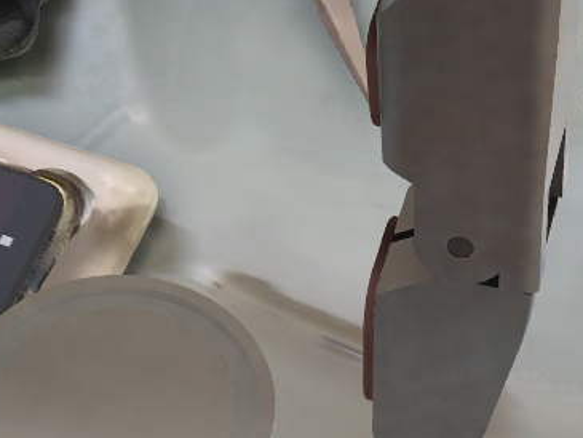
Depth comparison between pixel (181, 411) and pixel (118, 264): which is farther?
Pixel (118, 264).

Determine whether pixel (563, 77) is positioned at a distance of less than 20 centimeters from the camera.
No.

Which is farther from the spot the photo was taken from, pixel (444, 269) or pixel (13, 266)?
Pixel (13, 266).

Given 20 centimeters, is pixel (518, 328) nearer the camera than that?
No.

